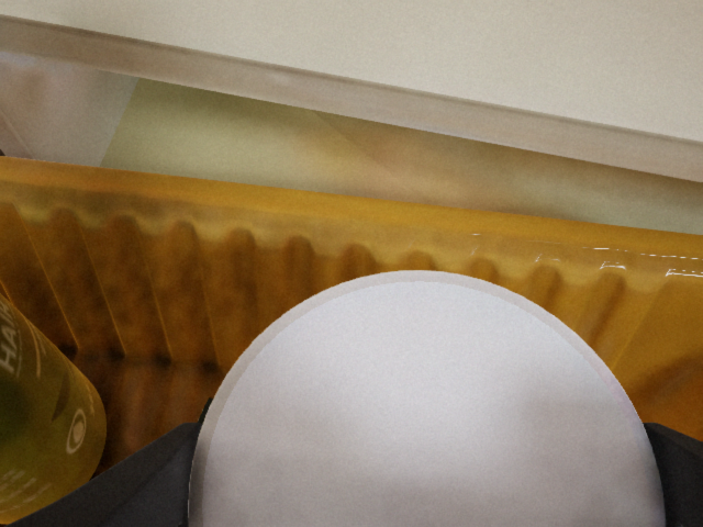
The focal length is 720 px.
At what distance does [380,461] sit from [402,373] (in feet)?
0.040

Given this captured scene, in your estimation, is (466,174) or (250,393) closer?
(250,393)

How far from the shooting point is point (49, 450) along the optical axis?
17.1 centimetres

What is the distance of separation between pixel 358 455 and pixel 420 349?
0.055 feet

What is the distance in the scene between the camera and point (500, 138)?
0.156 meters

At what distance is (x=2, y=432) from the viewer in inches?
5.85

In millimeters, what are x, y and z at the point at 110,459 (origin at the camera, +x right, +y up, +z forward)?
(-70, -57, 209)

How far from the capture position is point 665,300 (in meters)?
0.172

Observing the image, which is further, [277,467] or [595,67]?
[595,67]

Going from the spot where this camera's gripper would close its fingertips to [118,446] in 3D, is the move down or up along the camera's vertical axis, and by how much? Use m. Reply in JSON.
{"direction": "down", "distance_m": 0.025}

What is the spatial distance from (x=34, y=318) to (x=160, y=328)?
0.037m

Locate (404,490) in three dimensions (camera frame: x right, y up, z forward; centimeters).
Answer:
(0.7, -2.9, 9.3)

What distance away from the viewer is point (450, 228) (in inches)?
6.60

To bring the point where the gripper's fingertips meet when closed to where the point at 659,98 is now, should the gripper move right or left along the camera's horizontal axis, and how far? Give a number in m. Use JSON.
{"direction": "right", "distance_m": 0.054}

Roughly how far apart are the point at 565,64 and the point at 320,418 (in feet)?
0.322

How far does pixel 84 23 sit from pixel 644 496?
14.3cm

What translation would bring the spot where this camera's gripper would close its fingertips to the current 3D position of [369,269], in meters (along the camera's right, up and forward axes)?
(-0.005, 0.027, 0.071)

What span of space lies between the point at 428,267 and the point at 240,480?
0.091 meters

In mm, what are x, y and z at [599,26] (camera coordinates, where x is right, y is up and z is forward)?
(54, 52, 158)

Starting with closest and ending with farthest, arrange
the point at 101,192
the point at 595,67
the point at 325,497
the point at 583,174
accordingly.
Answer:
the point at 325,497, the point at 595,67, the point at 101,192, the point at 583,174

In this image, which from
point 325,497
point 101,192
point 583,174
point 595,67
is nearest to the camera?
point 325,497

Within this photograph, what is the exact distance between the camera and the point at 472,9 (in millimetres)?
160

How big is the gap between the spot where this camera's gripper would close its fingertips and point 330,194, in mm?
84

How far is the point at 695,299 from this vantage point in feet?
0.560

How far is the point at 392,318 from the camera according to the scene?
0.102 metres

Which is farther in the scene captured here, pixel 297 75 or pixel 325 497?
pixel 297 75

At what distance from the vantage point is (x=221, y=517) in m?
0.092
